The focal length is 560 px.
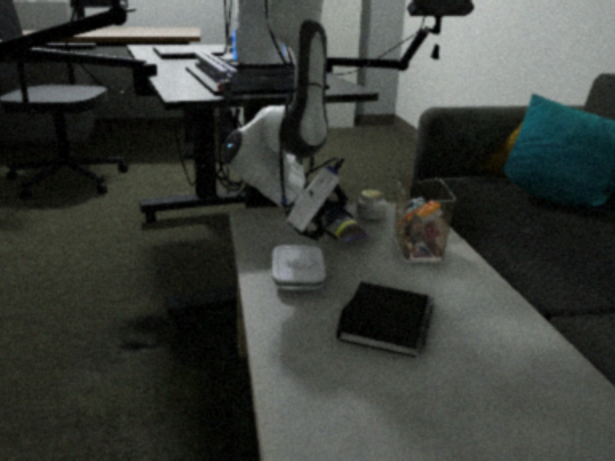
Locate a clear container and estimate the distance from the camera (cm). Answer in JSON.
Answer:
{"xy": [418, 237], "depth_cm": 123.1}

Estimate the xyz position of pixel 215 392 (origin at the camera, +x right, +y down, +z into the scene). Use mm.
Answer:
(-247, 435, 1499)

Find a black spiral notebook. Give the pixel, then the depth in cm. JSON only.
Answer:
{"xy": [378, 317], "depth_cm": 100.3}

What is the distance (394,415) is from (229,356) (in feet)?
3.016

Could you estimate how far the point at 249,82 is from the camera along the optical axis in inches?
61.11

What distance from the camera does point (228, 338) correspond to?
5.682 feet

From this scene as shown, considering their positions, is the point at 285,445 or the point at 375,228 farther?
the point at 375,228

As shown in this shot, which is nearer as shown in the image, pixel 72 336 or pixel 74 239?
pixel 72 336

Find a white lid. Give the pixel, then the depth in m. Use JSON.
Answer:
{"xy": [292, 276], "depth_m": 1.118}

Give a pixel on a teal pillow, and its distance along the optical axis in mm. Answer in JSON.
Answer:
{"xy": [578, 143], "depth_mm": 1635}

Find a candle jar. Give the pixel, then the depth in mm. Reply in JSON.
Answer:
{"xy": [367, 205], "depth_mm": 1461}

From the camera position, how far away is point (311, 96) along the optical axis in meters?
1.069

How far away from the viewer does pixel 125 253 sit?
88.40 inches

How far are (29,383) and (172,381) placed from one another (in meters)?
0.386

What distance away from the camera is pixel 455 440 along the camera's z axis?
0.768 m

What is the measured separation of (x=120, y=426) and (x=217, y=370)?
0.310 m

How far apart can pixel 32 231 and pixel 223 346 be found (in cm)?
124.3

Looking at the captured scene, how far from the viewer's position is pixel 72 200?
9.080ft

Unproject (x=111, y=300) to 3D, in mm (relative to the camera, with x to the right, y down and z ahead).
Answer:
(-678, 240, 1913)

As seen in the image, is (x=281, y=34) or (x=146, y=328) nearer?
(x=281, y=34)

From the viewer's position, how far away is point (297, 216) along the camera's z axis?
3.777 feet

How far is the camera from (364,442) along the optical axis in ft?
2.485
